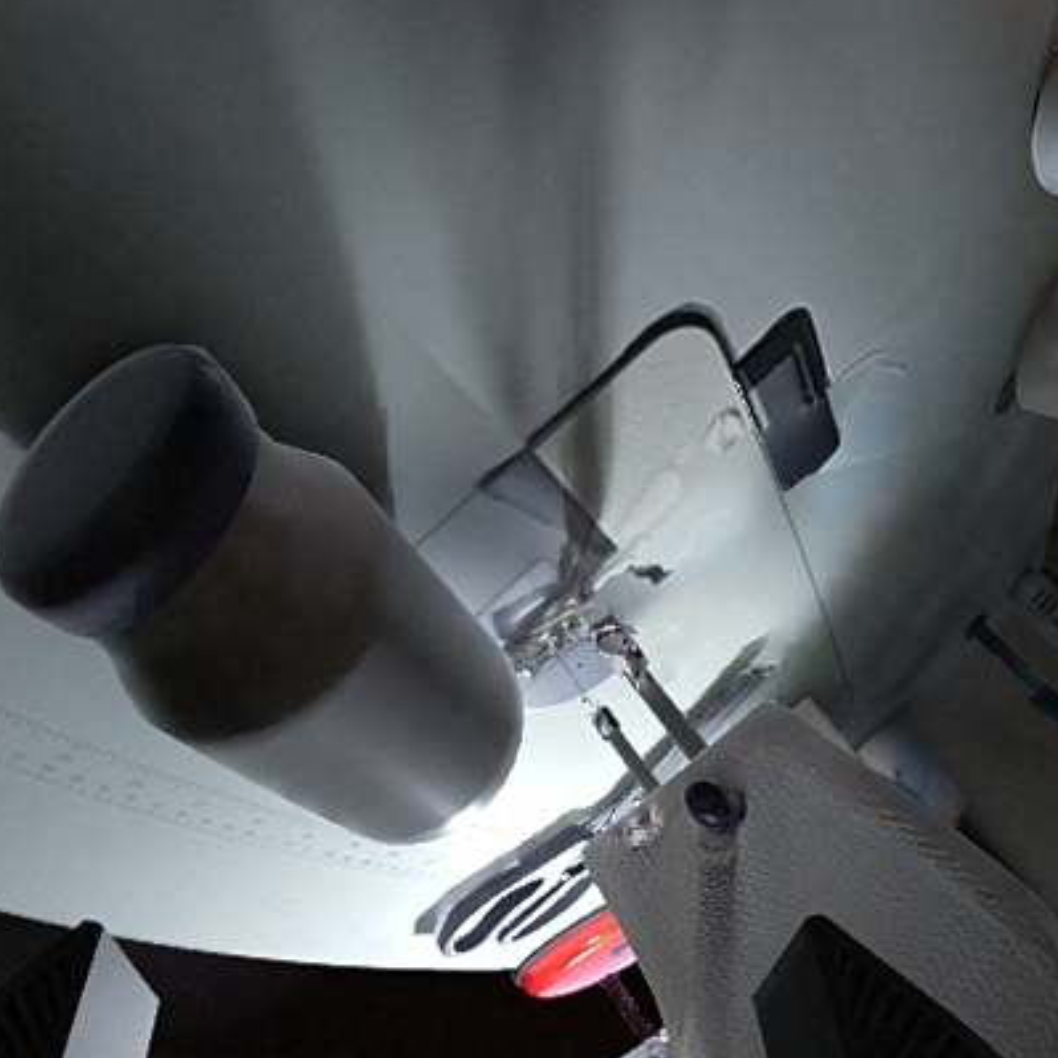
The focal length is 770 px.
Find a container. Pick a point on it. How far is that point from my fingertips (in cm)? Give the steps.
Where the fingertips would meet: pixel (454, 876), depth ≈ 10.8 cm
Container: pixel (414, 704), depth ≈ 12.8 cm
Ahead = object depth - fingertip depth = 12.8 - 10.8 = 2.0 cm
Right of the fingertips ≈ -0.7 cm
Down from the fingertips ≈ -2.3 cm
Straight-line distance = sqrt(ahead^2 + right^2 + down^2) = sqrt(2.0^2 + (-0.7)^2 + (-2.3)^2) = 3.1 cm
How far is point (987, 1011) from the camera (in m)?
0.10
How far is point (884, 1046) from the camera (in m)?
0.07
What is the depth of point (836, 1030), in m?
0.07
